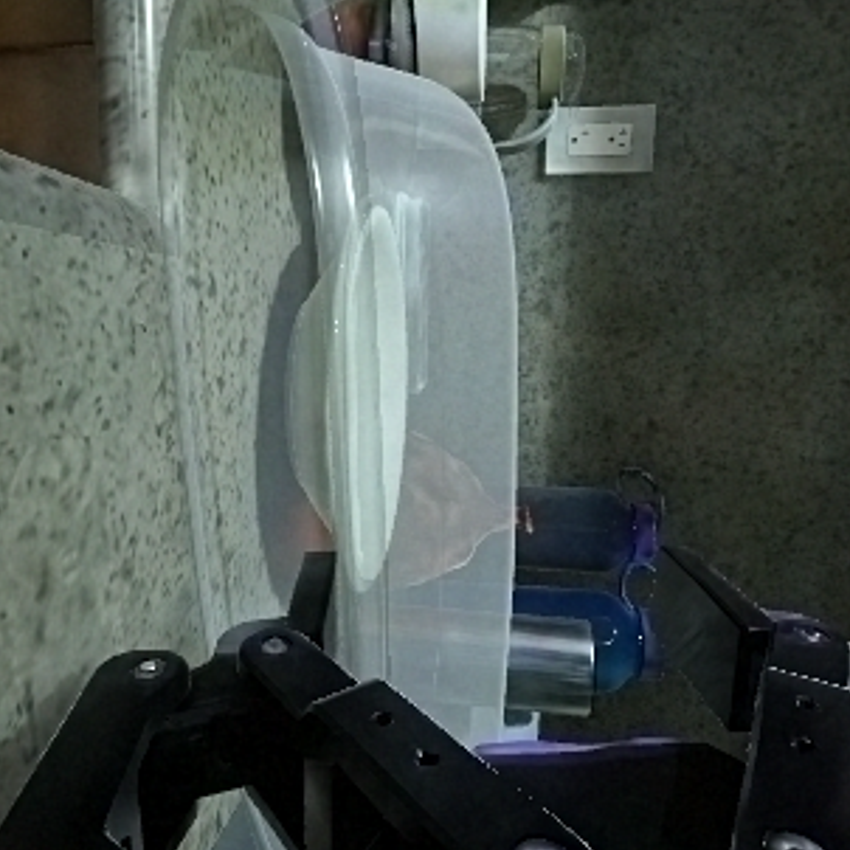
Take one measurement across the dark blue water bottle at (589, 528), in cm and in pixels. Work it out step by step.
True size ≈ 9.2 cm
Opposite edges: (589, 486), (589, 574)
Size in pixels = 574 − 486 = 88 px
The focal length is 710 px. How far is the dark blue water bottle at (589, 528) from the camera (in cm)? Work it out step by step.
Distance = focal length × true size ÷ size in pixels = 710 × 9.2 ÷ 88 = 74.2 cm
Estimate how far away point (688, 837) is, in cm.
7.9
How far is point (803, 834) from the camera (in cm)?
7.2
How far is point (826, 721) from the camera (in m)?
0.089
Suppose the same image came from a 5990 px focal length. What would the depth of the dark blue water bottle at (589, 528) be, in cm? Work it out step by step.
Distance = focal length × true size ÷ size in pixels = 5990 × 9.2 ÷ 88 = 626.2 cm
